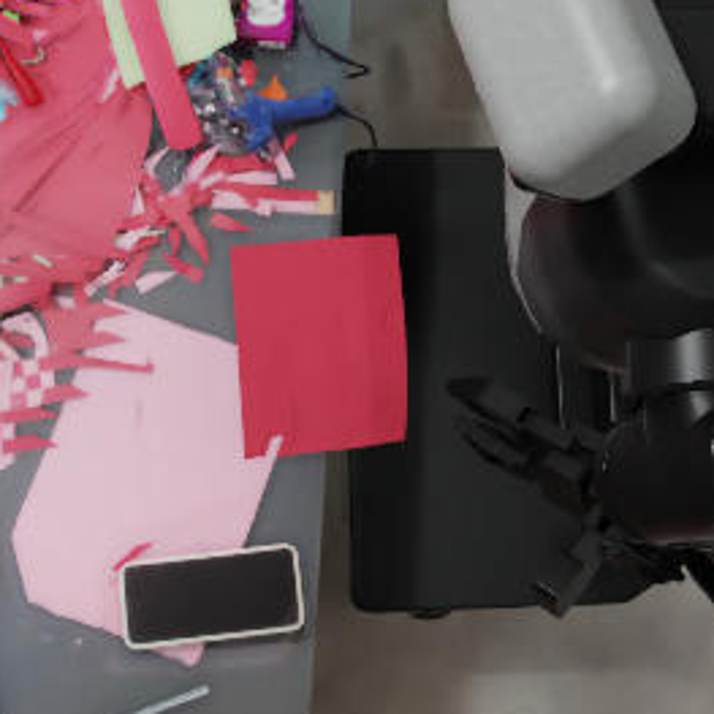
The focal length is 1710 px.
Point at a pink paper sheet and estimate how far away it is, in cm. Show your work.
Position in the image: (109, 479)
Endpoints: (93, 626), (208, 334)
Size in the image = sqrt((208 - 93)^2 + (626 - 334)^2) = 314 px
True size ≈ 29.7 cm
Distance from the camera = focal length * true size / size in the image = 1710 * 29.7 / 314 = 161.7 cm
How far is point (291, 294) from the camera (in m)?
1.698
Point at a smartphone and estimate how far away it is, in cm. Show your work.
Position in the image: (226, 595)
Endpoints: (122, 606), (301, 586)
Size in the image = sqrt((301 - 122)^2 + (606 - 586)^2) = 180 px
True size ≈ 16.7 cm
Distance from the camera = focal length * true size / size in the image = 1710 * 16.7 / 180 = 158.7 cm
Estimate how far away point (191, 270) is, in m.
1.698
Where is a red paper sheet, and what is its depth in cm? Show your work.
Position in the image: (324, 373)
Endpoints: (314, 239), (328, 450)
Size in the image = sqrt((328 - 314)^2 + (450 - 239)^2) = 211 px
True size ≈ 21.1 cm
Distance from the camera = focal length * true size / size in the image = 1710 * 21.1 / 211 = 171.0 cm
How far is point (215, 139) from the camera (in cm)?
172.8
